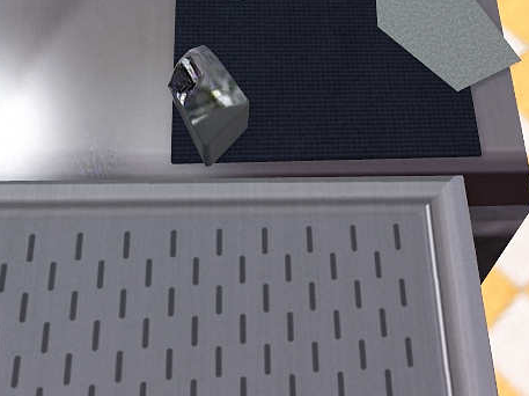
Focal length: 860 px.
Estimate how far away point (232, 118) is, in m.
1.104
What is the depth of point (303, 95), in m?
1.204
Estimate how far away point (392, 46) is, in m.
1.264
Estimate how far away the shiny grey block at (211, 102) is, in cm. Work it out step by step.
True size ≈ 14.1 cm
Opposite edges: (187, 52), (231, 143)
Size in the image = √((231 - 187)² + (143 - 52)²) = 101 px
Distance from the camera = focal length · true size / size in the image = 860 · 14.1 / 101 = 120.1 cm
